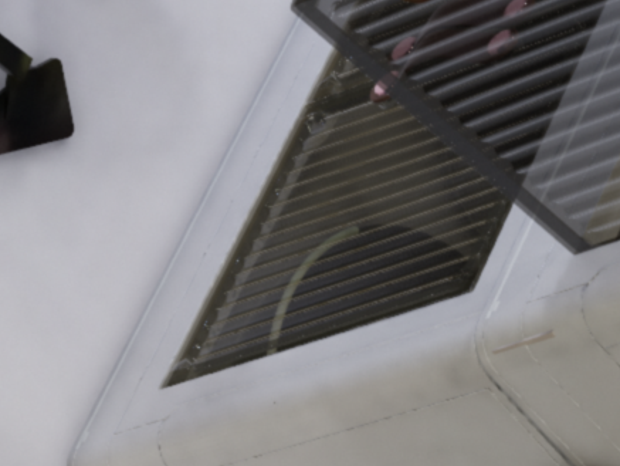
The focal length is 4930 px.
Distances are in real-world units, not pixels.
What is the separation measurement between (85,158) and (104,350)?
0.10 m

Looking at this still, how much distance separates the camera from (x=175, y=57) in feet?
8.02

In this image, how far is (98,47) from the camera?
2.41m

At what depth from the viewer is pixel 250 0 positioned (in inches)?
98.16

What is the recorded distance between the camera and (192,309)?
235.2cm

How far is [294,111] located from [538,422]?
0.33m

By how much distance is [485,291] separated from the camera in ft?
7.11

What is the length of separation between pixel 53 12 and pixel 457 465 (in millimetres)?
343

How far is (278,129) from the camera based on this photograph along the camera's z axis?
2.43 m

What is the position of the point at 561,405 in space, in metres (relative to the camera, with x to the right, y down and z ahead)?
(0.109, 0.075, 2.144)

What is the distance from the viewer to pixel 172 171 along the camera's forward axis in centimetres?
242.4

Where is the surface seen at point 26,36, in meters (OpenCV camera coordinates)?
(-0.137, -0.095, 2.375)

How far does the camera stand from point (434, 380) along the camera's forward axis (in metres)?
2.16

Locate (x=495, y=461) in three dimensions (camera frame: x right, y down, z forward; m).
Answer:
(0.083, 0.101, 2.187)

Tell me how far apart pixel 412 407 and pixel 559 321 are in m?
0.10

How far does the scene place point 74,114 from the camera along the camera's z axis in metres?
2.39
